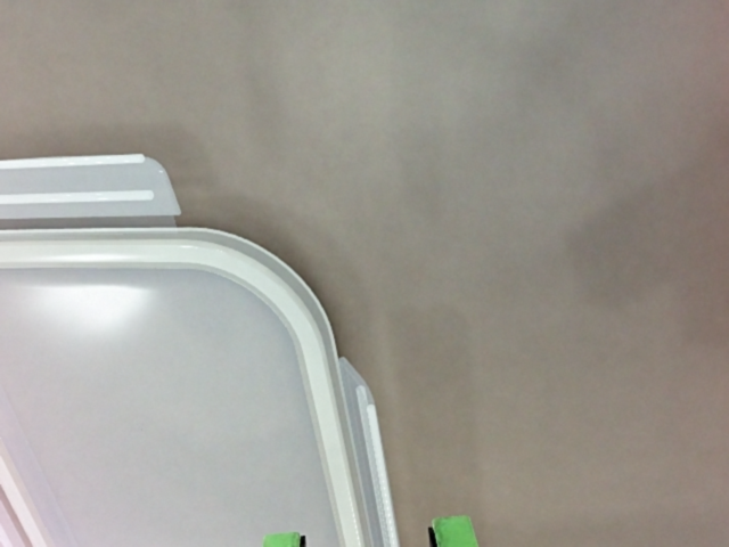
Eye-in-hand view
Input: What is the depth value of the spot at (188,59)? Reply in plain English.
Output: From the viewpoint of this photo, the spot at (188,59) is 168mm away.
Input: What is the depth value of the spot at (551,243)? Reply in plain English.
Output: From the viewpoint of this photo, the spot at (551,243) is 167mm away.
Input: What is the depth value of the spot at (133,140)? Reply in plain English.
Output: From the viewpoint of this photo, the spot at (133,140) is 183mm away.
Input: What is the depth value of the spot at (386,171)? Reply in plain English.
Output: From the viewpoint of this photo, the spot at (386,171) is 169mm away.
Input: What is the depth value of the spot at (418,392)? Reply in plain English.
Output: From the viewpoint of this photo, the spot at (418,392) is 200mm away.
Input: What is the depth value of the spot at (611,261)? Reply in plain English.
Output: From the viewpoint of this photo, the spot at (611,261) is 166mm away.
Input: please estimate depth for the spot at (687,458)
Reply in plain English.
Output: The distance between the lens and the spot at (687,458) is 187mm.
